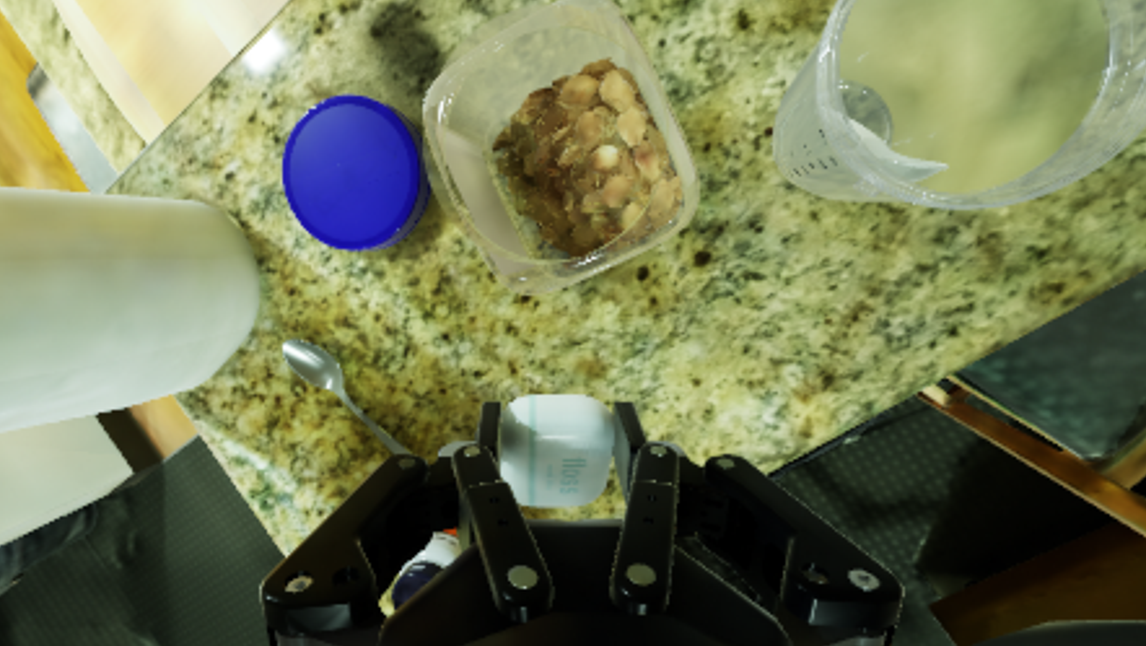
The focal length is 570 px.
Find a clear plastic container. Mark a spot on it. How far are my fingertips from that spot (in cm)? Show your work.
Where the fingertips would meet: pixel (556, 421), depth ≈ 21.9 cm
Clear plastic container: pixel (499, 125), depth ≈ 40.6 cm
Forward = object depth − fingertip depth = 40.6 − 21.9 = 18.7 cm
Right of the fingertips ≈ -3.0 cm
Down from the fingertips ≈ -17.7 cm
Distance = √(forward² + right² + down²) = √(18.7² + (-3.0)² + (-17.7)²) = 25.9 cm
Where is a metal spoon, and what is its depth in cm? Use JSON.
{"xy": [299, 356], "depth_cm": 46.5}
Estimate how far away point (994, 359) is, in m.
0.661
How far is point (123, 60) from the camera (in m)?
0.575
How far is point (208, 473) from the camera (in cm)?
172.7
